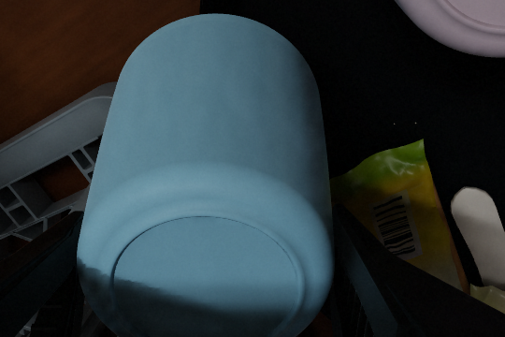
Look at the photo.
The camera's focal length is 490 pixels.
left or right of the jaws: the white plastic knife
right

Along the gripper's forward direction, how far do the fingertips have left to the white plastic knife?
78 mm

